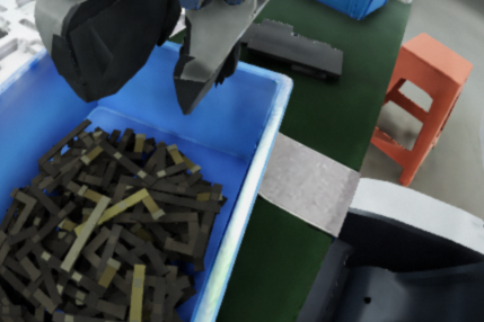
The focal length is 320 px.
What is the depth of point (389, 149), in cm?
116.0
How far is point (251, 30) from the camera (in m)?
0.29
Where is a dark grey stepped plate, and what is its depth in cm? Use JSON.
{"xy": [305, 54], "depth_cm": 26.9}
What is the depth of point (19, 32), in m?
0.20
